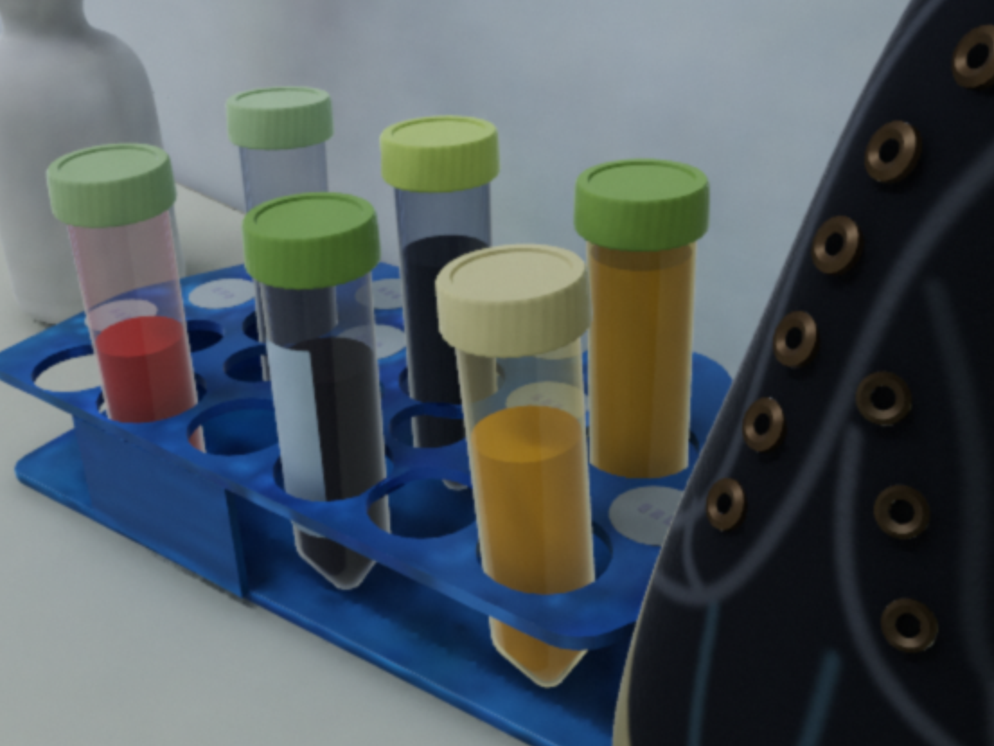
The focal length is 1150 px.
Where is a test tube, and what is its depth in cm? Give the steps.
Position in the image: (123, 295)
Opposite edges: (88, 326), (183, 312)
Span in the image = sqrt((183 - 88)^2 + (326 - 312)^2) = 96 px
Physical span: about 2.7 cm
Distance from the camera = focal length * physical span / span in the image = 1150 * 2.7 / 96 = 32.3 cm
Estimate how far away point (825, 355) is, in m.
0.193
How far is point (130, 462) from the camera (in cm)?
34.1
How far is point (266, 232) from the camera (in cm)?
27.4
